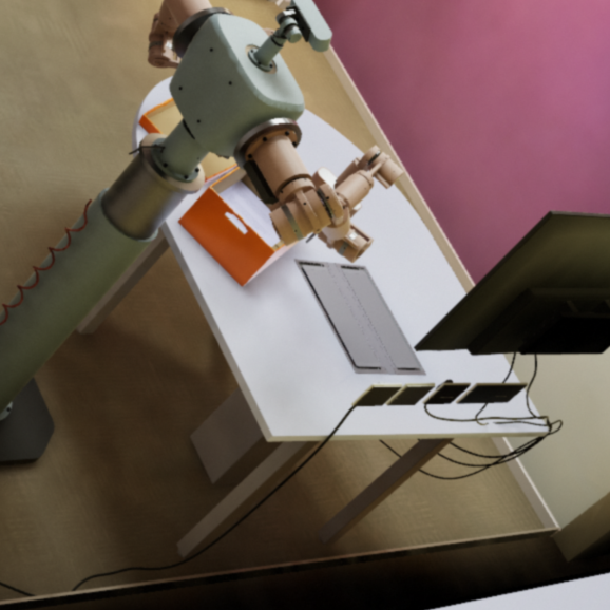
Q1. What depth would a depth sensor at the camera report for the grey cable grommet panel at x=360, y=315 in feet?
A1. 15.0 feet.

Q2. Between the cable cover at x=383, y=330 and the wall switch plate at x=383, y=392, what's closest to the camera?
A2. The wall switch plate.

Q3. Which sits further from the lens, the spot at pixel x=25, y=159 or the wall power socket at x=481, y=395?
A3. The spot at pixel x=25, y=159.

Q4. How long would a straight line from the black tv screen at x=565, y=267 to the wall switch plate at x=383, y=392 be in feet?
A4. 1.9 feet.

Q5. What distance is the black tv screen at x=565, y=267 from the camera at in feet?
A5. 13.3 feet.

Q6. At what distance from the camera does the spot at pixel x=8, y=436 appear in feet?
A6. 14.3 feet.

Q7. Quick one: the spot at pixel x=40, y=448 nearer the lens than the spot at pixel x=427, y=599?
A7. Yes.

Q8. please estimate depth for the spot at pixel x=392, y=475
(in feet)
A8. 15.8 feet.

